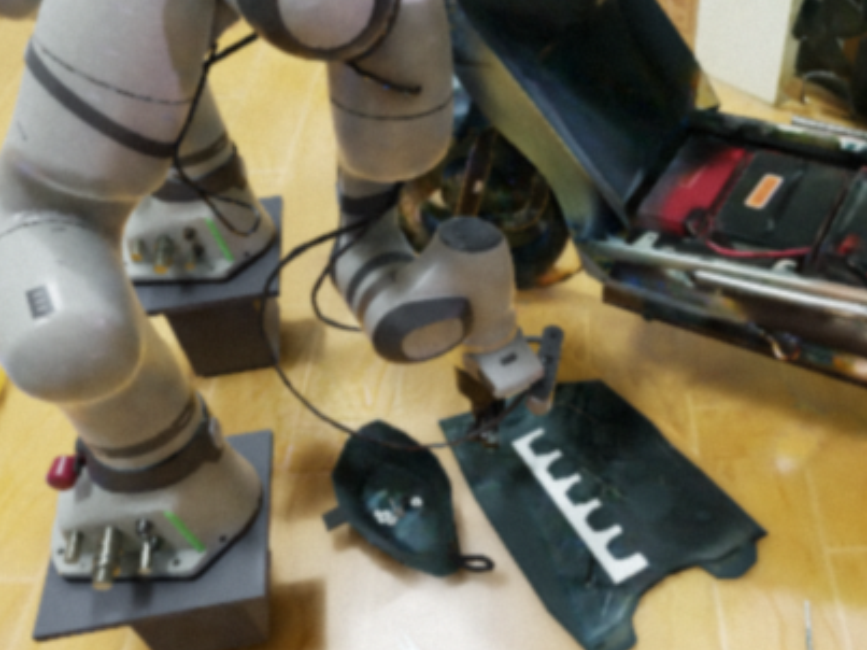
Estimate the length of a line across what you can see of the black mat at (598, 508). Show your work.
Real size: about 28.8 cm
Endpoints: (516, 565), (681, 452)
Apparent size = sqrt((681 - 516)^2 + (565 - 452)^2) = 200 px
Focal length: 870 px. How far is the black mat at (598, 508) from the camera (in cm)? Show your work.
Depth = focal length * real size / apparent size = 870 * 28.8 / 200 = 125.3 cm
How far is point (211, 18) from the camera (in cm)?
63.1
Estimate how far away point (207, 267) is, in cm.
122.8
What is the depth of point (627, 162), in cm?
110.8
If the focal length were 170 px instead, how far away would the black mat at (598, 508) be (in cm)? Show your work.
Depth = focal length * real size / apparent size = 170 * 28.8 / 200 = 24.5 cm
